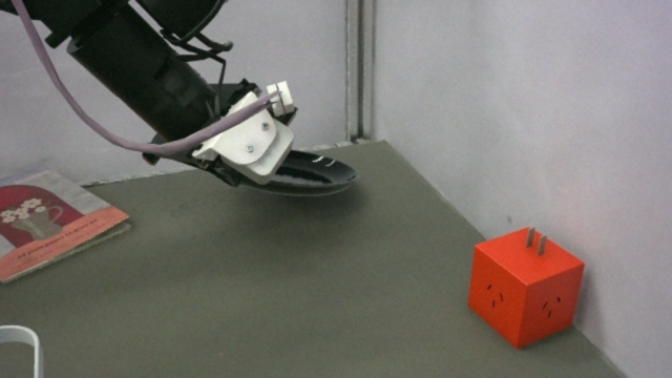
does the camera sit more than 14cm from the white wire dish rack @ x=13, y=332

yes

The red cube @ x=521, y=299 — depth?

Its depth is about 47.1cm.

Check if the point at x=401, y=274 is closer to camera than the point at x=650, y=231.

no

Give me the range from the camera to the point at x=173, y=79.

Close to 48.4cm.

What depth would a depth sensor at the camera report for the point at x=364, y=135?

Looks like 88.3cm.

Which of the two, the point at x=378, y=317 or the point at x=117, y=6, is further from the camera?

The point at x=378, y=317 lies farther out.

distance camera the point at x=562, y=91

About 49.1cm from the camera.

